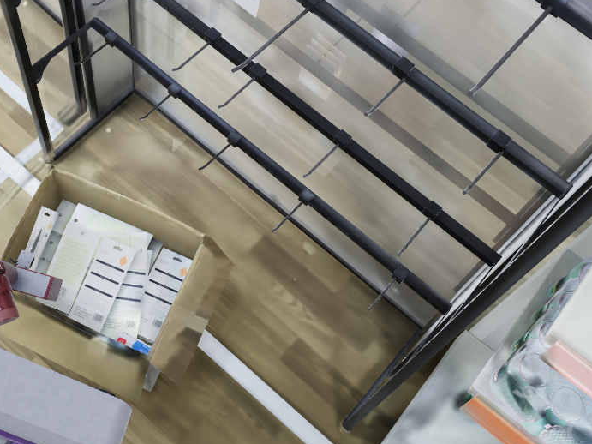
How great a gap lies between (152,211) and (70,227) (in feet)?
0.717

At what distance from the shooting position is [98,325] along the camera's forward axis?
186.4 centimetres

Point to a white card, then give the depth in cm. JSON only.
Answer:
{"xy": [43, 235], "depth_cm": 190.0}

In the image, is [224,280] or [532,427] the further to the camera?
[224,280]

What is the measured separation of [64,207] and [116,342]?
1.357ft

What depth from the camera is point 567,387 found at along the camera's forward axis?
4.384ft

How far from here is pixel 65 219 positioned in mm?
1943

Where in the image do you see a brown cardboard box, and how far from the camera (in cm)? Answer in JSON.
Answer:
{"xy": [179, 343], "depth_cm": 178.0}

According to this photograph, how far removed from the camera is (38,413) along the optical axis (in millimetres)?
586

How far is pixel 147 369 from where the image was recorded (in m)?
1.721

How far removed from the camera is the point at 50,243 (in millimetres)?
1959

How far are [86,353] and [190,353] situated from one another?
22.2 cm

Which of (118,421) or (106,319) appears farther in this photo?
(106,319)

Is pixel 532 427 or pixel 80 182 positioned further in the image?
pixel 80 182

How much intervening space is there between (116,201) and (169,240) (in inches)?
5.97

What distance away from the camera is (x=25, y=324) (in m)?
1.769

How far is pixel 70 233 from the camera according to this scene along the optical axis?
190.9cm

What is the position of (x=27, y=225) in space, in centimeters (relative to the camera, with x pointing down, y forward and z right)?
(0.8, 181.3, -58.4)

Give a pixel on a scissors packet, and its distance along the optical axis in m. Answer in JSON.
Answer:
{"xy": [112, 225], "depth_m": 1.933}

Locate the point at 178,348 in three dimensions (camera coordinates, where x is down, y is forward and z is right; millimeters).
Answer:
(268, 1779, -249)
